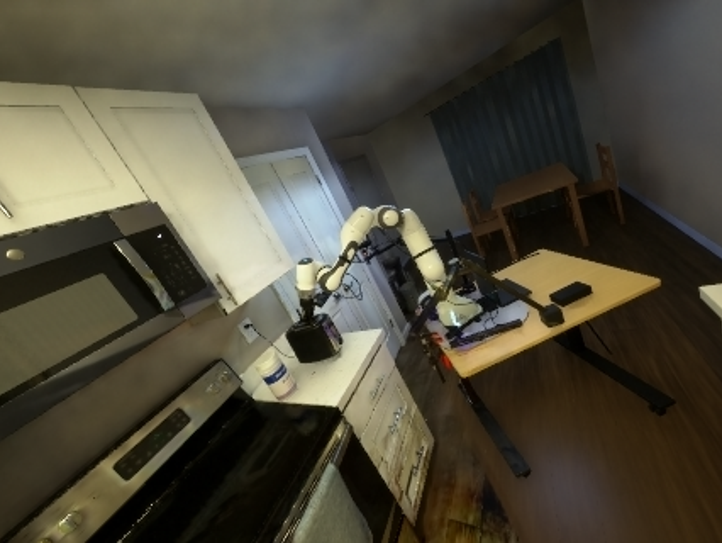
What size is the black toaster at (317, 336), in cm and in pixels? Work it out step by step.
Real size ≈ 24.2 cm
Endpoints: (293, 351), (335, 327)
Size in pixels = sqrt((335 - 293)^2 + (351 - 327)^2) = 48 px
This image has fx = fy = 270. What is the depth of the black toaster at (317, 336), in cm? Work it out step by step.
Depth = focal length * real size / size in pixels = 270 * 24.2 / 48 = 136.1 cm
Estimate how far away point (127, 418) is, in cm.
106.8
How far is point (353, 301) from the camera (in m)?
2.33
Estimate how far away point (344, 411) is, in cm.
110.7
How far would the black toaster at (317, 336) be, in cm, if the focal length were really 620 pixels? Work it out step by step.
Depth = focal length * real size / size in pixels = 620 * 24.2 / 48 = 312.6 cm
